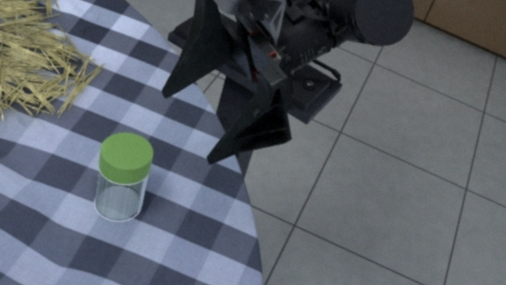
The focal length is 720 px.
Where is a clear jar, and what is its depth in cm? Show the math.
Location: (121, 207)
Endpoints: (96, 193), (142, 199)
Size in pixels = √((142 - 96)² + (199 - 193)²) = 46 px
Actual size ≈ 4.6 cm
Depth = focal length · actual size / size in pixels = 720 · 4.6 / 46 = 72.0 cm
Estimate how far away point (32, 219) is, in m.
0.699
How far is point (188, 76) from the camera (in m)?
0.712
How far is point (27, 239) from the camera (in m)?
0.681
